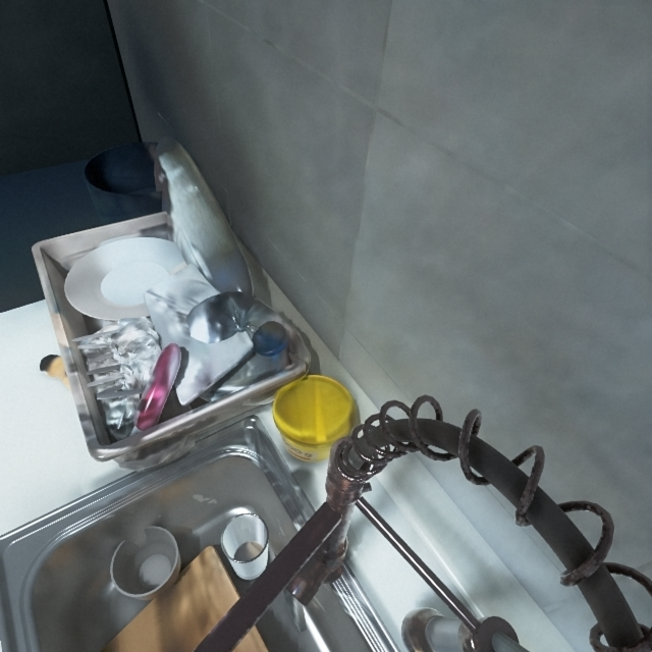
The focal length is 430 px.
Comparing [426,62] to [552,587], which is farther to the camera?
[552,587]

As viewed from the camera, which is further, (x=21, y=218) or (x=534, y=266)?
(x=21, y=218)

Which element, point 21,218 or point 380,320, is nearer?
point 380,320

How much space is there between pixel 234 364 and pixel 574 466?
44.2 cm

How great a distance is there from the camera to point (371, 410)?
0.653 metres

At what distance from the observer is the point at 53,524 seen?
23.47 inches

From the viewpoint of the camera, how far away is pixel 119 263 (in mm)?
836

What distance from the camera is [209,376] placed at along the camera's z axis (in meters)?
0.624

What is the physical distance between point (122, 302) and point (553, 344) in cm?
69.2

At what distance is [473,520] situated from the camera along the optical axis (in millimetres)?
535

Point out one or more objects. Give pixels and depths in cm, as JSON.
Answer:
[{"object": "blue lid", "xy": [265, 344], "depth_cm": 66.6}, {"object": "glass", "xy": [242, 539], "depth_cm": 72.1}, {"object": "pink utensil", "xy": [153, 397], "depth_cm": 57.8}]

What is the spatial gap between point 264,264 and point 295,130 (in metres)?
0.317

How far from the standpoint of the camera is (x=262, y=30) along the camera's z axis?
1.732ft

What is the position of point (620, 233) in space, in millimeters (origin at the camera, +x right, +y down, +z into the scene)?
(182, -57, 268)

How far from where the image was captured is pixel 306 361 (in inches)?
26.72

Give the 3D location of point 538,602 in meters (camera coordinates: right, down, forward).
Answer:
(0.236, 0.308, 0.483)

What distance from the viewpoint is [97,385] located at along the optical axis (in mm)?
651

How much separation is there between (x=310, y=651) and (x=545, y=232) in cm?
67.7
